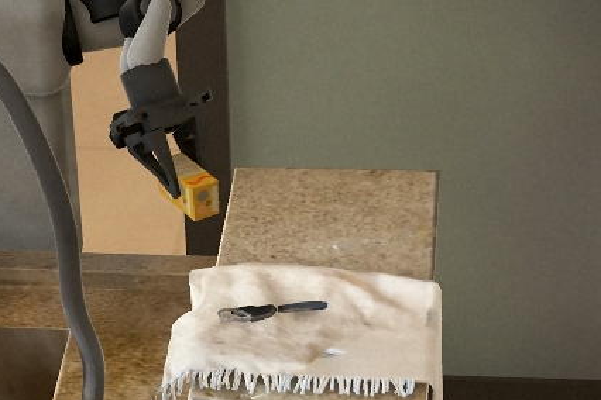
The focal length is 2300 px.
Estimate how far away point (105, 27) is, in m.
2.723
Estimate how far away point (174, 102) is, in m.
2.463
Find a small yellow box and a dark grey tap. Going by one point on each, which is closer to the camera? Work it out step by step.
Small yellow box: pixel (203, 192), depth ≈ 245.6 cm
Dark grey tap: pixel (7, 89), depth ≈ 211.2 cm
Comparison: 211.2 < 245.6
Closer: dark grey tap
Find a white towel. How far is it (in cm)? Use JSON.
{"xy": [357, 316], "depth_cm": 234.0}
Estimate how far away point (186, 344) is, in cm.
230.8
